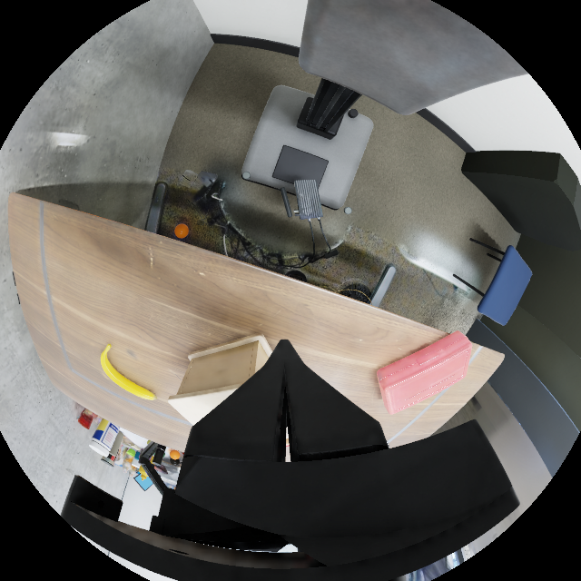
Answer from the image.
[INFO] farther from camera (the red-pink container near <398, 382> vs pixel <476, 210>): Pixel <476, 210>
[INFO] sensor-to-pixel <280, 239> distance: 115.0 cm
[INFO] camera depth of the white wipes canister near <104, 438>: 60.2 cm
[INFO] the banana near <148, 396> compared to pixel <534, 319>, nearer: The banana near <148, 396>
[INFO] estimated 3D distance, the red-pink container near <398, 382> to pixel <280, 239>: 94.7 cm
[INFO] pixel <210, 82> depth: 74.1 cm
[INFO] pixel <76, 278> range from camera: 28.6 cm
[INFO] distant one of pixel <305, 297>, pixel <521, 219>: Pixel <521, 219>
